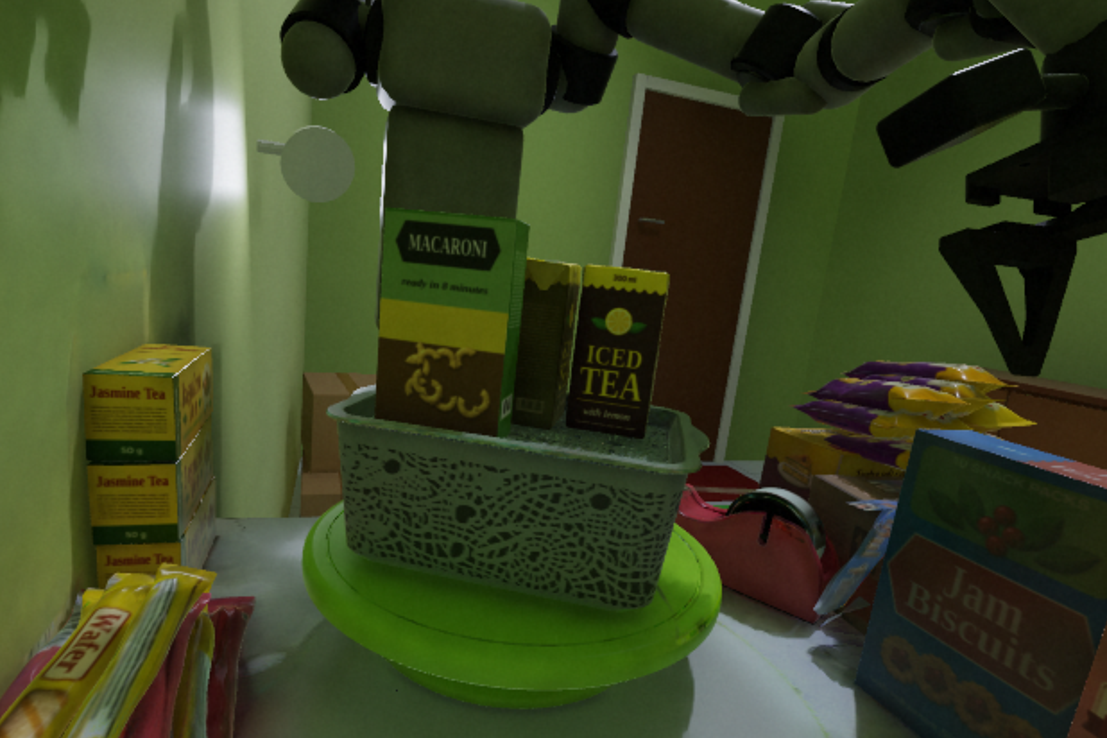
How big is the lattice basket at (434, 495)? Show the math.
Actual size ≈ 21.2 cm
Edge pixels: (342, 495), (667, 546)
Apparent size = √((667 - 342)² + (546 - 495)²) = 329 px
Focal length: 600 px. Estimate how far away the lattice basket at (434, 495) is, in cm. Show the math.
Distance from the camera = focal length × actual size / apparent size = 600 × 21.2 / 329 = 38.7 cm
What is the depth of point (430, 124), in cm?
71.2
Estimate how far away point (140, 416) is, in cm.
40.9
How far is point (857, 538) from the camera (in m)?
0.545
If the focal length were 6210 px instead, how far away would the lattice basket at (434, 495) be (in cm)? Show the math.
Distance from the camera = focal length × actual size / apparent size = 6210 × 21.2 / 329 = 400.2 cm
